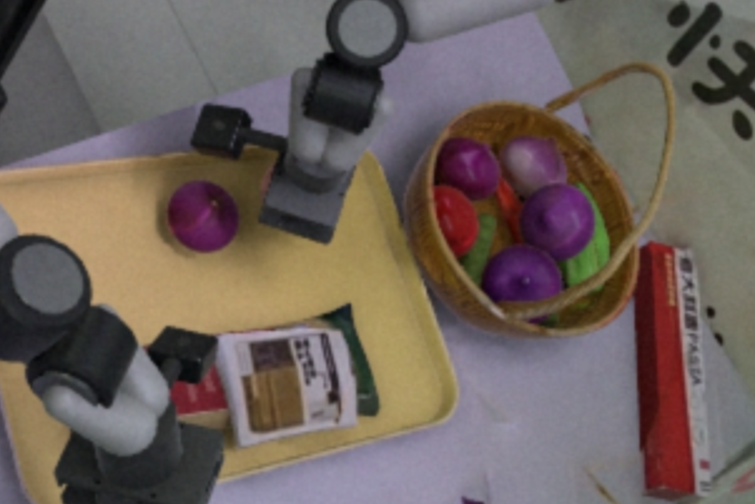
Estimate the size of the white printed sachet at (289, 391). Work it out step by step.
True span ≈ 9.7 cm
Edges: (277, 331), (298, 435)
Apparent span = √((298 − 277)² + (435 − 331)²) = 106 px
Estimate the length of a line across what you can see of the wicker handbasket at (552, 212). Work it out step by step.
True span ≈ 25.5 cm
Edges: (523, 103), (585, 333)
Apparent span = √((585 − 523)² + (333 − 103)²) = 238 px
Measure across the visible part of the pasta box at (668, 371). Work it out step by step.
True span ≈ 28.9 cm
Edges: (660, 243), (677, 503)
Apparent span = √((677 − 660)² + (503 − 243)²) = 261 px
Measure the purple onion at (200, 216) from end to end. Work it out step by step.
True span ≈ 6.8 cm
Edges: (165, 216), (240, 216)
Apparent span = 240 − 165 = 75 px
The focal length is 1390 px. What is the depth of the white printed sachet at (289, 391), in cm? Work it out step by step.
Distance from the camera = focal length × true span ÷ apparent span = 1390 × 9.7 ÷ 106 = 127.2 cm
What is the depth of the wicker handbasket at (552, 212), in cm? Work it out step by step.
Distance from the camera = focal length × true span ÷ apparent span = 1390 × 25.5 ÷ 238 = 148.9 cm
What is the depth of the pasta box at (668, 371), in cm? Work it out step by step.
Distance from the camera = focal length × true span ÷ apparent span = 1390 × 28.9 ÷ 261 = 153.9 cm
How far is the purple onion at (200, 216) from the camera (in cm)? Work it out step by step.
Distance from the camera = focal length × true span ÷ apparent span = 1390 × 6.8 ÷ 75 = 126.0 cm
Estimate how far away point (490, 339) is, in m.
1.428
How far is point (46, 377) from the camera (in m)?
0.850
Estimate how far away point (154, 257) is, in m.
1.269
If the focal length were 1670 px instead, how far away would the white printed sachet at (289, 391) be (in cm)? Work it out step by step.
Distance from the camera = focal length × true span ÷ apparent span = 1670 × 9.7 ÷ 106 = 152.8 cm
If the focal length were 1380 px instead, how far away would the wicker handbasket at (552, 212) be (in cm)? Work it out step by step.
Distance from the camera = focal length × true span ÷ apparent span = 1380 × 25.5 ÷ 238 = 147.9 cm
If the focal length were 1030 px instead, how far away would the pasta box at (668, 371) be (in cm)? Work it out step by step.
Distance from the camera = focal length × true span ÷ apparent span = 1030 × 28.9 ÷ 261 = 114.0 cm
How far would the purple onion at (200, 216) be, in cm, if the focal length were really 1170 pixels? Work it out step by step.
Distance from the camera = focal length × true span ÷ apparent span = 1170 × 6.8 ÷ 75 = 106.1 cm
